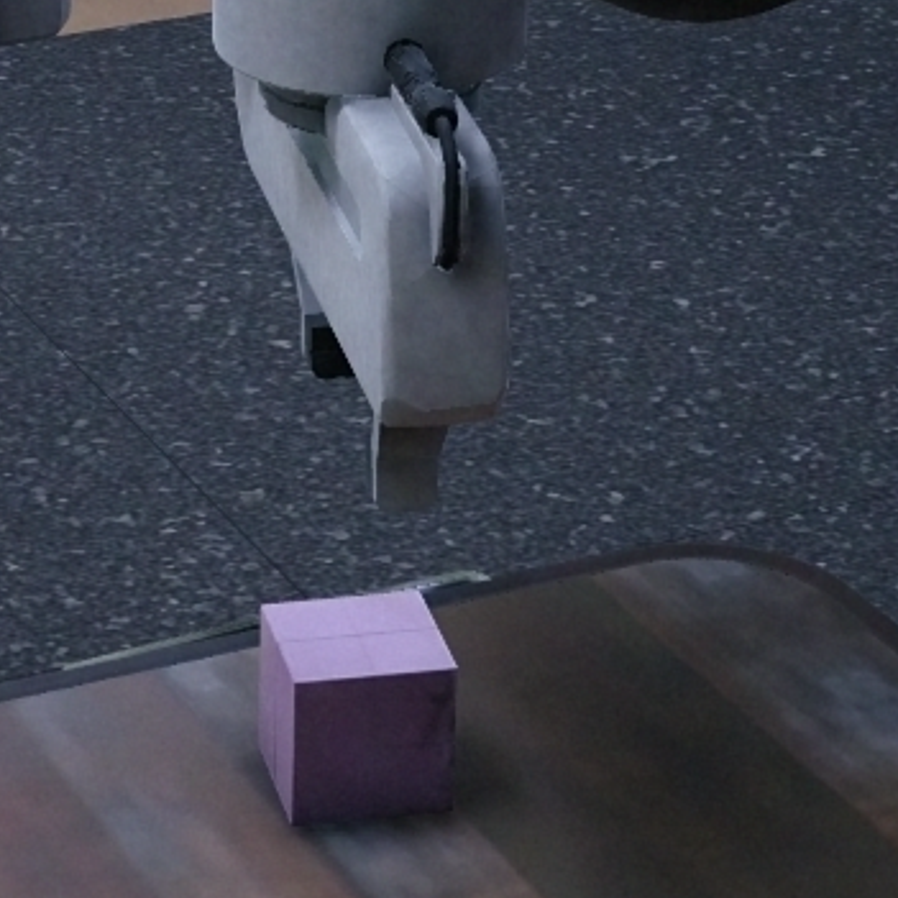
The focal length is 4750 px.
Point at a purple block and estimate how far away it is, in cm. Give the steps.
Pixel: (356, 679)
Opposite edges: (348, 596), (368, 818)
Size in pixels = √((368 - 348)² + (818 - 596)²) = 223 px
Physical size ≈ 6.8 cm
Depth = focal length × physical size / size in pixels = 4750 × 6.8 / 223 = 144.8 cm
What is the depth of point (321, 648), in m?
1.40
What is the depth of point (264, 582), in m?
3.02
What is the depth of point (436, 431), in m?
1.32
